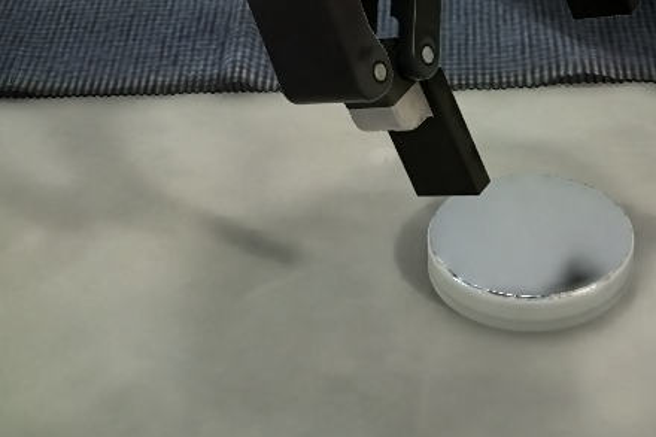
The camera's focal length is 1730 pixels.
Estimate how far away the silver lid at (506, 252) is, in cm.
52.3
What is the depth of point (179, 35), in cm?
65.2
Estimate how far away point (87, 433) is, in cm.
48.5
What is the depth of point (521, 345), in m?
0.506
